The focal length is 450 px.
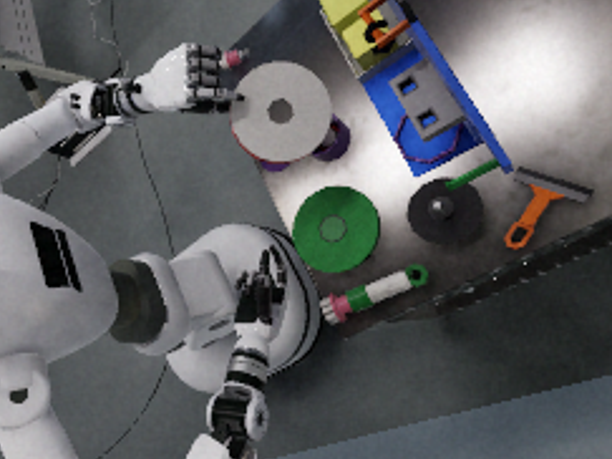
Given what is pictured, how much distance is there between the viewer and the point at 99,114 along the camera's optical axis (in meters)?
0.712

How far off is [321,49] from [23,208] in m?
0.582

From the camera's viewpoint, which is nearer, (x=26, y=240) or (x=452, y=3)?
(x=26, y=240)

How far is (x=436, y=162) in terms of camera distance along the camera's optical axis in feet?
2.334

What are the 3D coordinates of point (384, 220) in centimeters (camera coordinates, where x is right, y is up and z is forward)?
(10.5, 1.2, 73.5)

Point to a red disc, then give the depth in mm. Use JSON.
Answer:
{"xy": [308, 102], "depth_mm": 647}

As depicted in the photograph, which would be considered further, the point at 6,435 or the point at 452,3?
the point at 452,3

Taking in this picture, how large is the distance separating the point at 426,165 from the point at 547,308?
0.791 metres

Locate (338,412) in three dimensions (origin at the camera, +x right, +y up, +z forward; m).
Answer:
(0.082, -0.588, 1.480)

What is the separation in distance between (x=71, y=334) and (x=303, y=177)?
47.4cm

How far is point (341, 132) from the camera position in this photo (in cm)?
73.3

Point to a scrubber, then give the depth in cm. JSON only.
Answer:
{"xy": [389, 283], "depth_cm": 69.0}

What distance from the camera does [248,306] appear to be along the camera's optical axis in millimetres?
710

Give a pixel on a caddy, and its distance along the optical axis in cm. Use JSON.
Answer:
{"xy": [414, 69], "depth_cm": 61.9}

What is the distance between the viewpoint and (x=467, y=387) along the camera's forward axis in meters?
1.358

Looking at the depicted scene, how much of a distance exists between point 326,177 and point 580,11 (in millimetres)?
371

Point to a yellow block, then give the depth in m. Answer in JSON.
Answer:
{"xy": [336, 1], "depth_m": 0.745}

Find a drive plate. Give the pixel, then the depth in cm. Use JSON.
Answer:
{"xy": [454, 208], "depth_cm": 66.8}

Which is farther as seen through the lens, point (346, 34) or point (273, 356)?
point (273, 356)

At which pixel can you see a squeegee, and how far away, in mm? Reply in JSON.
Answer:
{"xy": [535, 210], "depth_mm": 650}

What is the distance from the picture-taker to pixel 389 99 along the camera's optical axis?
0.752 m

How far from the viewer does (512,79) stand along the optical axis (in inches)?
27.35

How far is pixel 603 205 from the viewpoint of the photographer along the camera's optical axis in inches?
25.07
